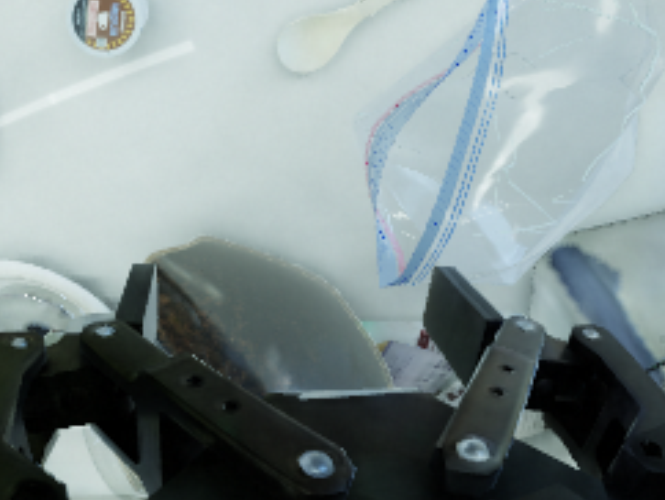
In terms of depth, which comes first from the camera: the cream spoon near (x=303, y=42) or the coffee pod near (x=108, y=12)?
coffee pod
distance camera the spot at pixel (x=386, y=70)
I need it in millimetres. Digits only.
364
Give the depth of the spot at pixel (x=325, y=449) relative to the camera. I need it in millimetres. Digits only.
77
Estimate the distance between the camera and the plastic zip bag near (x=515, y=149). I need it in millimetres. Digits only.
309
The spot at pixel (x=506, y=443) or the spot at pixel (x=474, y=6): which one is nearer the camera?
spot at pixel (x=506, y=443)
